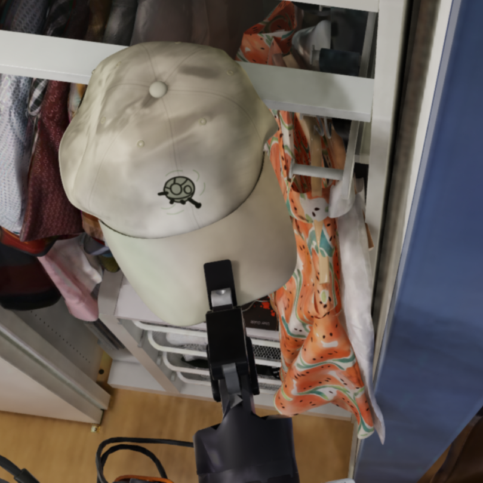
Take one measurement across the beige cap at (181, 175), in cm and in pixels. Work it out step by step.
Actual span ~ 24.6 cm
Edge pixels: (107, 57), (260, 298)
Apparent span = sqrt((260 - 107)**2 + (298 - 57)**2) = 285 px
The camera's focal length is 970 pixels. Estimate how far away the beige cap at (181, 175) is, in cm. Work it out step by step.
Depth = focal length * actual span / apparent span = 970 * 24.6 / 285 = 83.7 cm
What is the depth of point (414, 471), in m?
1.98
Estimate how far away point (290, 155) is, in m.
1.23
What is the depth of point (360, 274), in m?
1.14
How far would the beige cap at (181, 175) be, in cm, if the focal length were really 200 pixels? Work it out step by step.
Depth = focal length * actual span / apparent span = 200 * 24.6 / 285 = 17.3 cm
